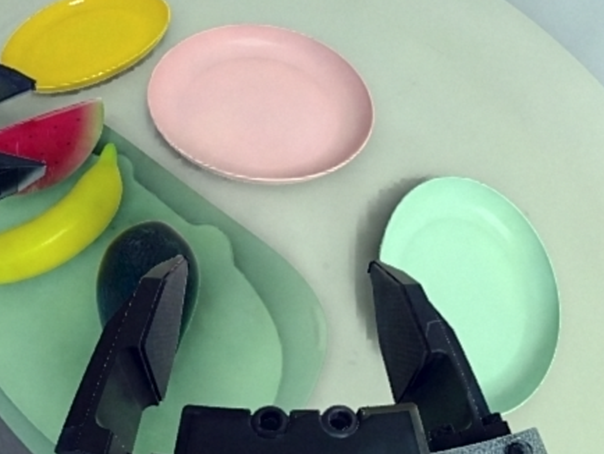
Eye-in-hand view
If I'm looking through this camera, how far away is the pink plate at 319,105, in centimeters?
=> 30.1 cm.
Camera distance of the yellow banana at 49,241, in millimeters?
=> 164 mm.
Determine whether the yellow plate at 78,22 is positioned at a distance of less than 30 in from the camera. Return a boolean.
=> True
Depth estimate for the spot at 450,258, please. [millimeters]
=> 262 mm.
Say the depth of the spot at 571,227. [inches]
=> 13.1 in.
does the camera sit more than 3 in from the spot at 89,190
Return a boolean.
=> True
